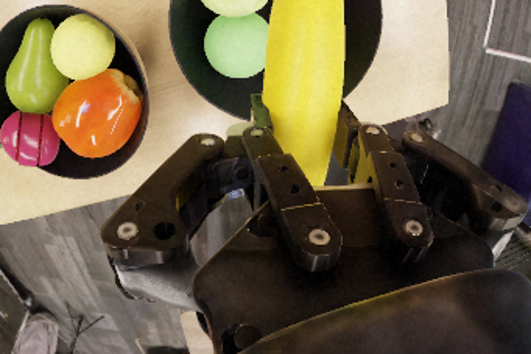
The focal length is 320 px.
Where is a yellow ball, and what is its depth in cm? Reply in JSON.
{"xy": [86, 56], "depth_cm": 23.4}
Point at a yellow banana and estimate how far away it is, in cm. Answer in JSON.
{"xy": [315, 52], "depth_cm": 12.9}
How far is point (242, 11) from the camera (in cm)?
22.9
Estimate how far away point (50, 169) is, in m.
0.284
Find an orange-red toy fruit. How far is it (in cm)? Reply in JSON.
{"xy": [105, 108], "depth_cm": 24.7}
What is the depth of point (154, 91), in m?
0.319
